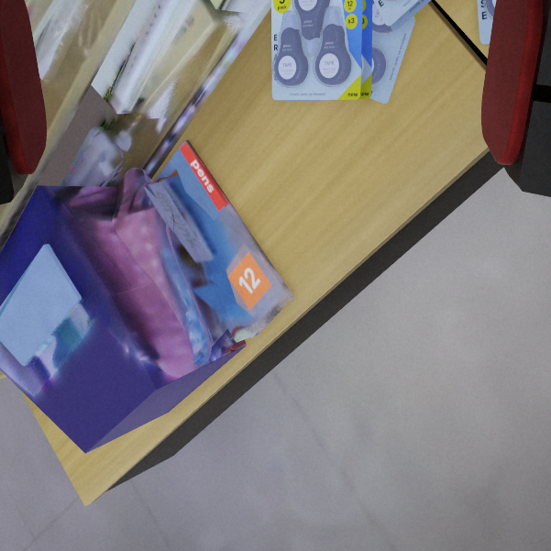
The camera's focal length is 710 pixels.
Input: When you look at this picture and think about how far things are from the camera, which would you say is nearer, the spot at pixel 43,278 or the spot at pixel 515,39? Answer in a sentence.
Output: The spot at pixel 515,39 is in front.
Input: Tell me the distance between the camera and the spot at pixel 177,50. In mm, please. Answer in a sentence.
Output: It's 946 mm away.
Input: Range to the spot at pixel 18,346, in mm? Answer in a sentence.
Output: That's 1064 mm.
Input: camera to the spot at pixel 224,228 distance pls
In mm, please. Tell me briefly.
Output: About 1020 mm from the camera.
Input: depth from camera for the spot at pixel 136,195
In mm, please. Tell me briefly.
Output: Looks like 1000 mm.
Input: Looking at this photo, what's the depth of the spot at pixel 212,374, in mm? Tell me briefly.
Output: 1105 mm from the camera.
